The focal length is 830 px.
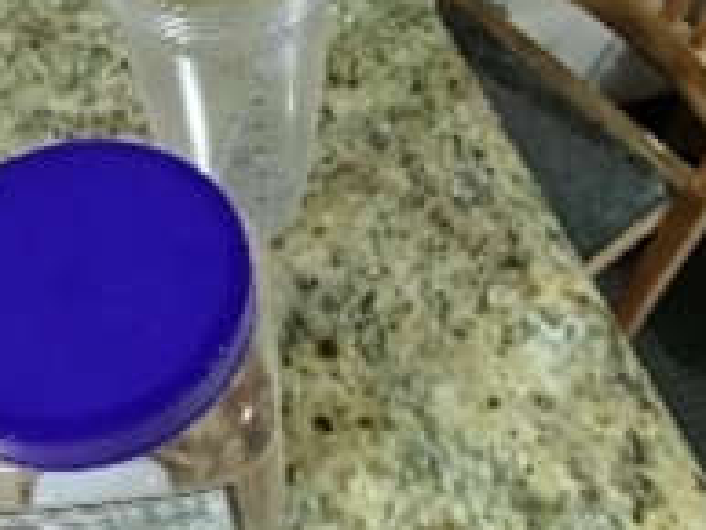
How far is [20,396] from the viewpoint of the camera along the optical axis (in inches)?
9.28

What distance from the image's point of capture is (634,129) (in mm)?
1022

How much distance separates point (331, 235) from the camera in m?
0.48

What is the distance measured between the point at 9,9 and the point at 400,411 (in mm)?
399

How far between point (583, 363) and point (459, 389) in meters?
0.07

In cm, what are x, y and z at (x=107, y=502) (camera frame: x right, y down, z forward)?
(-8.3, 8.0, 27.8)

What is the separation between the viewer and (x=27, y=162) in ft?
0.92

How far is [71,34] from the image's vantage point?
21.94 inches

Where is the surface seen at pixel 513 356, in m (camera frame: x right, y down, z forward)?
(0.082, 0.047, 0.446)

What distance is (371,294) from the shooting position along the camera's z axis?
46.1 cm

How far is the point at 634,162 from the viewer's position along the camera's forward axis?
96.9 cm

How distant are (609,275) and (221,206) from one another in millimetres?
1462

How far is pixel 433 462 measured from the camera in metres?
0.41

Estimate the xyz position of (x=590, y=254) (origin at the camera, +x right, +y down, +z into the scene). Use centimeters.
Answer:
(25.8, -1.3, 94.4)

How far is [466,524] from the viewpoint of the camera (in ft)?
1.31

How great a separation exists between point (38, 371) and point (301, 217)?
0.26 m

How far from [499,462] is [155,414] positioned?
22.5 cm
